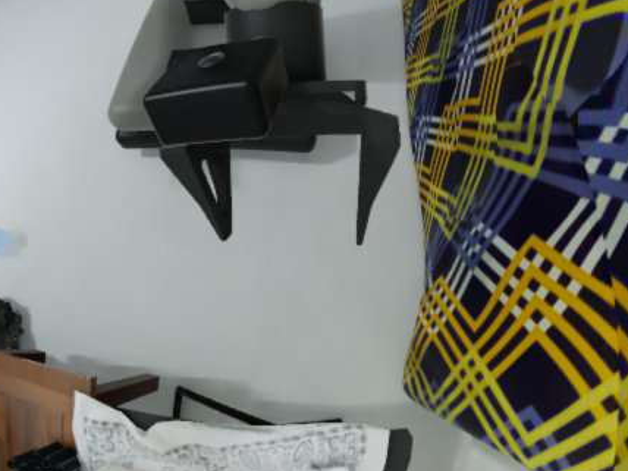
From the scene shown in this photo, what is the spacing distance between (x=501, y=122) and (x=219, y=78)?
43.7cm

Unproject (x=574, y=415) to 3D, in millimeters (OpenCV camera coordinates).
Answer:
(229, 147, 225)

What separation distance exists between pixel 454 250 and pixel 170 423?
50.0 centimetres

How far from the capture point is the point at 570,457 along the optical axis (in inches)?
8.42

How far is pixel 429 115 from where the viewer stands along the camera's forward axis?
0.769 m

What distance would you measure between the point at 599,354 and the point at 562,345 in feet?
0.171

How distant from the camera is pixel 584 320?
24.1cm

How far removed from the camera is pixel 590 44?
0.701 feet

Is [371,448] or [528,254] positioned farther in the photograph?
[371,448]

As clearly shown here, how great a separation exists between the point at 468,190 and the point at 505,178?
153 mm

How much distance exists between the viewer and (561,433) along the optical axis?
236 mm

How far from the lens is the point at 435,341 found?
54.2 cm

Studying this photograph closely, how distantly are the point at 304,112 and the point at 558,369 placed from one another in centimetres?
30.8

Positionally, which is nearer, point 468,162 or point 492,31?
point 492,31

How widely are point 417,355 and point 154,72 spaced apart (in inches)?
31.94

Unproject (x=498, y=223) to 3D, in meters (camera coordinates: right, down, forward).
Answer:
(0.226, -0.018, 0.403)

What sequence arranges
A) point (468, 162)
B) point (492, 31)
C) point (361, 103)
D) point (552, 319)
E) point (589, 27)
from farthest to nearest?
point (468, 162), point (492, 31), point (552, 319), point (589, 27), point (361, 103)

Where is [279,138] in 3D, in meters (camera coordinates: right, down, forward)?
(-0.074, -0.214, 0.771)

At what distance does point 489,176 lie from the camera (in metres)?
0.476

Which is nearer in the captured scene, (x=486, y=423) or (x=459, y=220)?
(x=486, y=423)

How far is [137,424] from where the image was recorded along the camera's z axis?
0.379 meters

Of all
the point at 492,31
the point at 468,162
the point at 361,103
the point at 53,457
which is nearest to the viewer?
the point at 361,103

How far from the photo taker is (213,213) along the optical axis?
0.224 meters
